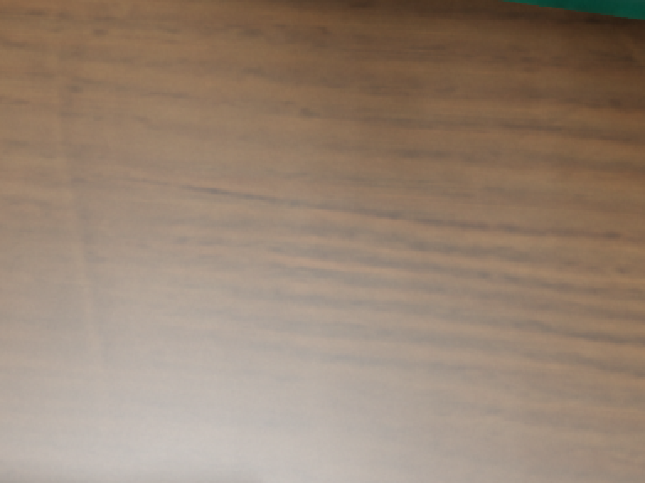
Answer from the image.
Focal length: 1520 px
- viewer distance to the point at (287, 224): 22cm
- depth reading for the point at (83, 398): 23cm
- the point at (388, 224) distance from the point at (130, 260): 4cm
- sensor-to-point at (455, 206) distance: 22cm
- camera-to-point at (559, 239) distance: 22cm
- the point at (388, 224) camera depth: 22cm
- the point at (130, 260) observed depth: 23cm
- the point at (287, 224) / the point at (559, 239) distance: 4cm
